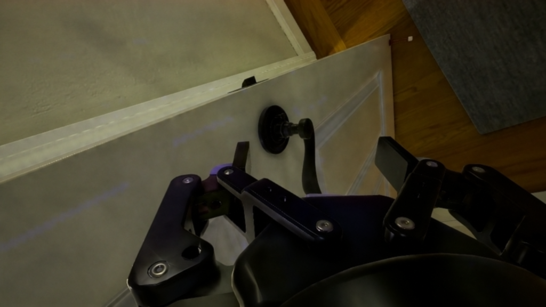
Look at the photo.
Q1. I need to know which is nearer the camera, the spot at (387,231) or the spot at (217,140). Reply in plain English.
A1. the spot at (387,231)

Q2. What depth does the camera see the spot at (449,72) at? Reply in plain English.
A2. Its depth is about 906 mm.

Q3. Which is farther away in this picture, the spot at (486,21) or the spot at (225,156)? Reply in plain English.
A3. That would be the spot at (486,21).

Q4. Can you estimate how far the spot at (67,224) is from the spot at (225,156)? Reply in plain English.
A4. I get 135 mm.

